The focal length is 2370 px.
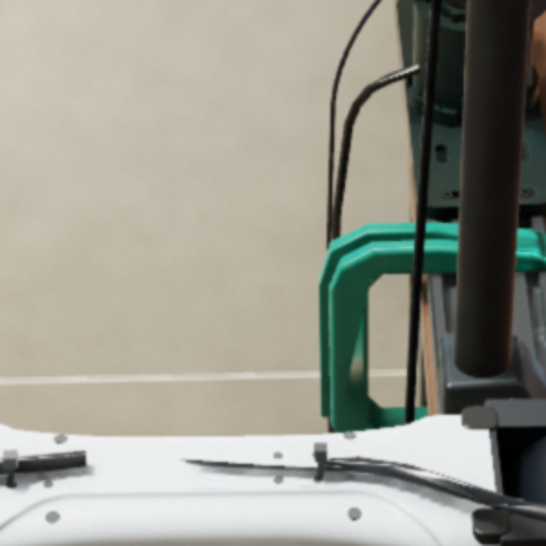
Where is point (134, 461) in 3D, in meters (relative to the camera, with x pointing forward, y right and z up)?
(0.743, -0.043, -0.059)

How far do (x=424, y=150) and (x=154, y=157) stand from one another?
1.026 meters

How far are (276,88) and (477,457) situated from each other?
4.016 ft

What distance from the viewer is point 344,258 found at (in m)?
1.145

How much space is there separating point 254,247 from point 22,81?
257 mm

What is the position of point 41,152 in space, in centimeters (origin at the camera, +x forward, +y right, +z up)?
(198.7, -19.5, 10.1)

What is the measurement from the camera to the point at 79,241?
2045 millimetres

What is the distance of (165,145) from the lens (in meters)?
1.983

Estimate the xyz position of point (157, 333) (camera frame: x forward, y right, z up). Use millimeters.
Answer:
(2109, -102, -54)

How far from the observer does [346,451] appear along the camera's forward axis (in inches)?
29.34

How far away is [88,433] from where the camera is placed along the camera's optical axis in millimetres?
2174

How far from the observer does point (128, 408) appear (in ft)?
7.071

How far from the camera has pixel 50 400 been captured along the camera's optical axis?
214.9cm

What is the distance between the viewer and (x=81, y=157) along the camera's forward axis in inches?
78.37

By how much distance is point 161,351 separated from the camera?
2122 millimetres
